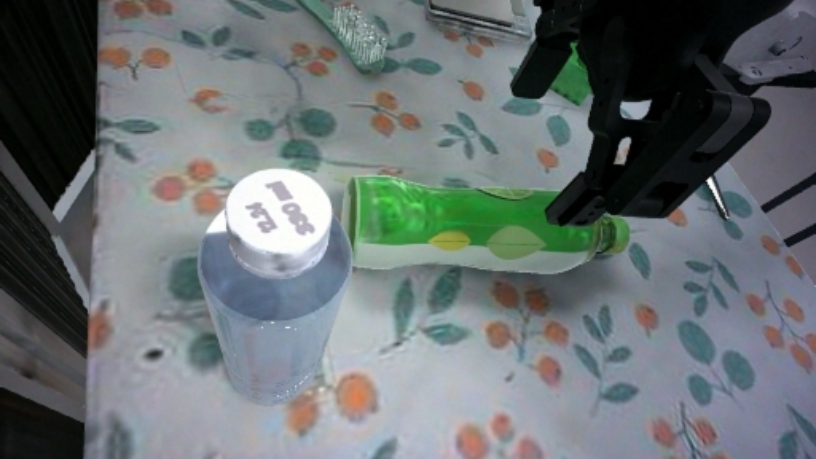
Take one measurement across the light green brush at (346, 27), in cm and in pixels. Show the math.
Actual span ~ 3.1 cm
Edge pixels: (334, 38), (360, 15)
Span in pixels = sqrt((360 - 334)**2 + (38 - 15)**2) = 35 px
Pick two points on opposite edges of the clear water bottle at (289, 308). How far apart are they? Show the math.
Actual span ~ 4.4 cm
Edge pixels: (207, 305), (337, 310)
Span in pixels = sqrt((337 - 207)**2 + (310 - 305)**2) = 130 px
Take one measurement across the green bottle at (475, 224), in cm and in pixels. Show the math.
Actual span ~ 5.5 cm
Edge pixels: (474, 267), (476, 188)
Span in pixels = sqrt((476 - 474)**2 + (267 - 188)**2) = 79 px
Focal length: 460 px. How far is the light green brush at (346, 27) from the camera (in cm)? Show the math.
Distance from the camera = focal length * actual span / span in pixels = 460 * 3.1 / 35 = 40.7 cm
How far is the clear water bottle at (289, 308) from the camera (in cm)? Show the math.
Distance from the camera = focal length * actual span / span in pixels = 460 * 4.4 / 130 = 15.6 cm
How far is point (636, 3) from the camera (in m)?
0.18
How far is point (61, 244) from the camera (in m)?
0.92
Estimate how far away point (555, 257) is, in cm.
31.8
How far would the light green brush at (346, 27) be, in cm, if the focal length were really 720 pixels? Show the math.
Distance from the camera = focal length * actual span / span in pixels = 720 * 3.1 / 35 = 63.8 cm
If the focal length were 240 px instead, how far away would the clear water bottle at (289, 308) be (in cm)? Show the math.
Distance from the camera = focal length * actual span / span in pixels = 240 * 4.4 / 130 = 8.1 cm
